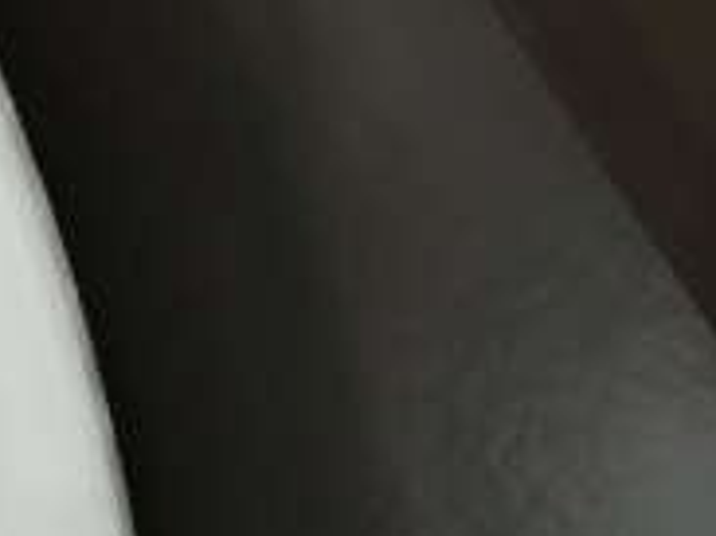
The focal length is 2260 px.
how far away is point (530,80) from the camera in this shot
approx. 14.6 centimeters
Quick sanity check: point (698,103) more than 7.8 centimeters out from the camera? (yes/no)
yes
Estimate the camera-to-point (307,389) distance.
approx. 16.2 centimeters
